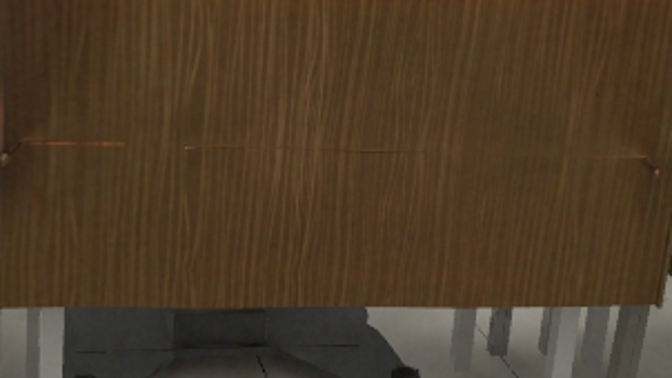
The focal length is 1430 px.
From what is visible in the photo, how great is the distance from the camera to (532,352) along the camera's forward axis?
3.54 metres

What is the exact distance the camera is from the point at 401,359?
11.278 feet

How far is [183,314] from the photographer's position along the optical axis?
3269 mm

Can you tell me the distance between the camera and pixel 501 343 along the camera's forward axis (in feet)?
11.47

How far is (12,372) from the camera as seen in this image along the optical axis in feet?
10.48

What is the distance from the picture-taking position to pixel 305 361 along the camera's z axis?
128.89 inches

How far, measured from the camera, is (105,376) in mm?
3113

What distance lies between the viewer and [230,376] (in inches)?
128.57

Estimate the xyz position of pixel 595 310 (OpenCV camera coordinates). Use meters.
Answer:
(0.622, 0.291, 3.429)

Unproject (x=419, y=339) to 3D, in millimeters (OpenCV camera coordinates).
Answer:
(208, 374, 3560)

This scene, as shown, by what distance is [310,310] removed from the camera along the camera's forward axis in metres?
3.54
